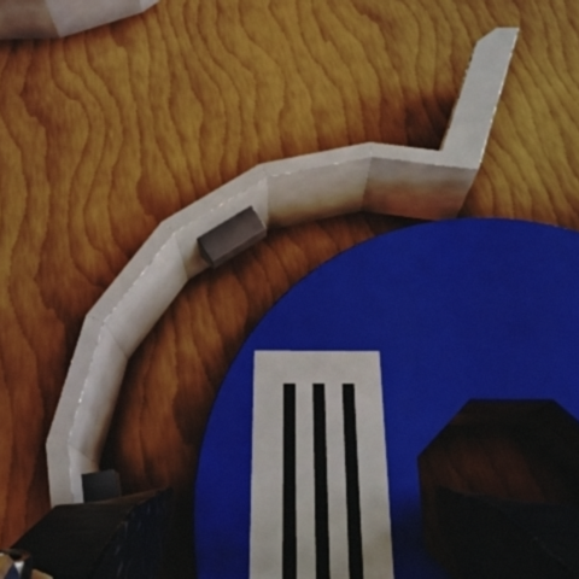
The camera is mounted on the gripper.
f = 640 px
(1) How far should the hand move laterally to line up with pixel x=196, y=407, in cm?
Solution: left by 2.5
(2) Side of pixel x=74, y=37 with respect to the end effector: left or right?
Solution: left
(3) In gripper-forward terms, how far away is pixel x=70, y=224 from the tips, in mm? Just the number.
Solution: 40
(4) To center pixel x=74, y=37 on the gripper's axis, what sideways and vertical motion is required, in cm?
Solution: left by 7.0, up by 12.5
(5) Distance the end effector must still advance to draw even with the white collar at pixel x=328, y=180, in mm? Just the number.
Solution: 24
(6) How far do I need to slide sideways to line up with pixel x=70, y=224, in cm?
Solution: left by 6.1
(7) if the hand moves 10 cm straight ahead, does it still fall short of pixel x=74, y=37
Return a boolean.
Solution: False
